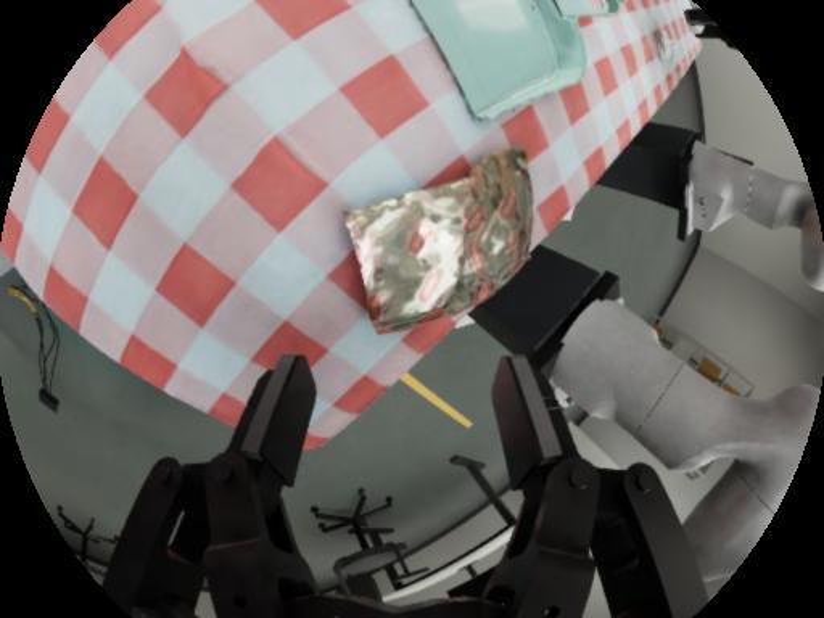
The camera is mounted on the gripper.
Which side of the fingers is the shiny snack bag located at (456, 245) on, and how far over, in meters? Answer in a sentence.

In the left-right direction, the shiny snack bag located at (456, 245) is displaced from the claw by 0.030 meters to the right.

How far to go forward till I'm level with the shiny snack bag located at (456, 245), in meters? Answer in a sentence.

The shiny snack bag located at (456, 245) lies ahead of the gripper tips, along the gripper axis, by 0.101 meters.

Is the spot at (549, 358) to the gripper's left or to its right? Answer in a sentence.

The spot at (549, 358) lies to the gripper's right.

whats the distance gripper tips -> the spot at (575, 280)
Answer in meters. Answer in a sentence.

The straight-line distance between the gripper tips and the spot at (575, 280) is 0.339 meters.

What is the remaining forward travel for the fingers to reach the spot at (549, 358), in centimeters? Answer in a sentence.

Projected onto the approach axis, the distance from the fingertips to the spot at (549, 358) comes to 16.2 centimeters.

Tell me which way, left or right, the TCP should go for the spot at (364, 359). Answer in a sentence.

The spot at (364, 359) is positioned to the gripper's left.

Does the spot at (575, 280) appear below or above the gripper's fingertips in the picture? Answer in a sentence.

The spot at (575, 280) appears above the gripper's fingertips in the picture.

